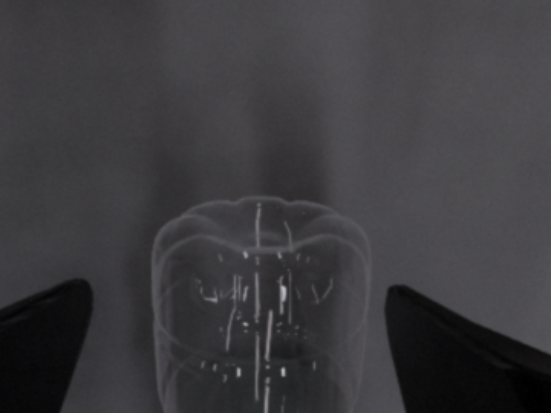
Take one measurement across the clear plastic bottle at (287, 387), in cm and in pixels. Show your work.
True size ≈ 5.8 cm
Edges: (157, 387), (359, 387)
Apparent size = 359 − 157 = 202 px
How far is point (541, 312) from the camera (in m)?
0.214
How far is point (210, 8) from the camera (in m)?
0.146
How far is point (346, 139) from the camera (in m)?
0.169
